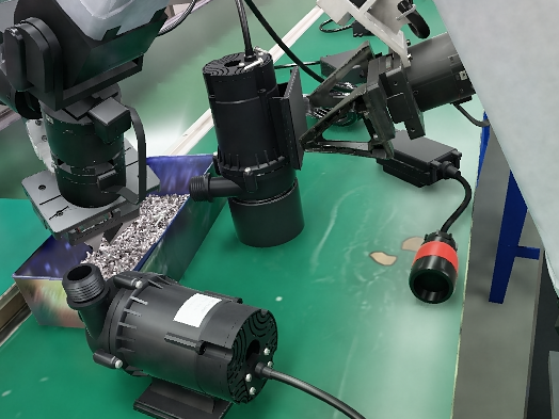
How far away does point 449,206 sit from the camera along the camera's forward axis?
0.585 meters

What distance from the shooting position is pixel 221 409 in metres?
0.404

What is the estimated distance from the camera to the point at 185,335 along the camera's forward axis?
372mm

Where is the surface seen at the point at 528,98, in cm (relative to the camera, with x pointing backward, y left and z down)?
(-21.3, -9.3, -4.1)

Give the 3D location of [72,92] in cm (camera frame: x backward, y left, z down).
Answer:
(-37.4, 13.8, -7.8)

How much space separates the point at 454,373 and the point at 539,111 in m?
0.247

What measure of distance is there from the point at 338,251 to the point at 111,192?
222 mm

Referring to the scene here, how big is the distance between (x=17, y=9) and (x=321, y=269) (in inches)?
12.84

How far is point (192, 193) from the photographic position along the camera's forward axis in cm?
54.9

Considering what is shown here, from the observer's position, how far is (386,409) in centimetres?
38.8

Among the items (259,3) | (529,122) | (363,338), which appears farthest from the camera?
(259,3)

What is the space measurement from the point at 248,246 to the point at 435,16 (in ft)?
2.739

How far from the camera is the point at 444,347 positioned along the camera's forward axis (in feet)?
1.402

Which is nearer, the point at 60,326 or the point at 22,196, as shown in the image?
the point at 60,326

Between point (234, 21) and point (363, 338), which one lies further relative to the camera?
point (234, 21)

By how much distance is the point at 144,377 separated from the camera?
1.472 feet

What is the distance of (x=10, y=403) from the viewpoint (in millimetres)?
448
